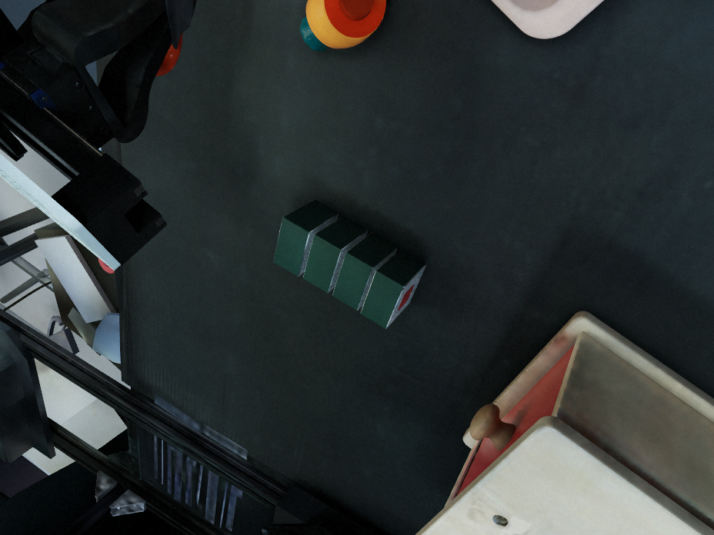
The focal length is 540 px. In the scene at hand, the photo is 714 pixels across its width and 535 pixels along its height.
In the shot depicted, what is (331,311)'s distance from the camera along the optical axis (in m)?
0.424

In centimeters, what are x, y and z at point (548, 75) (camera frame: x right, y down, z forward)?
(9.9, -9.9, 27.4)

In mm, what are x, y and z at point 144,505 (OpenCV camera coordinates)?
(-271, 306, 707)

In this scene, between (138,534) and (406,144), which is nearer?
(406,144)

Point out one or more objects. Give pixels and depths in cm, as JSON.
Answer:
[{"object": "dark green block", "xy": [401, 280], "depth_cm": 33.5}]

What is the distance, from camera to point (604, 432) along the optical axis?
25.8 cm

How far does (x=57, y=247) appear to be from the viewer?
34.34 inches

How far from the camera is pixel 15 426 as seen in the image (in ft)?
2.437

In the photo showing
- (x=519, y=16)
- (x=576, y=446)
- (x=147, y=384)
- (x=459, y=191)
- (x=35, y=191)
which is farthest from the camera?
(x=147, y=384)

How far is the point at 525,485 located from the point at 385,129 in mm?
217

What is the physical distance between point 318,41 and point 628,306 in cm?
23.3

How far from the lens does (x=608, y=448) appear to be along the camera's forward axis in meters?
0.251

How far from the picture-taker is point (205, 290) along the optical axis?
0.489 metres

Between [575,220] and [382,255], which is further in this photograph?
[382,255]

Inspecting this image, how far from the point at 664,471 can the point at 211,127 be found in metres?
0.359

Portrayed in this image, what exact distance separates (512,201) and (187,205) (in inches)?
10.50

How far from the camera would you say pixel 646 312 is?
0.299 metres

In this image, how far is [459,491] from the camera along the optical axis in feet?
1.129
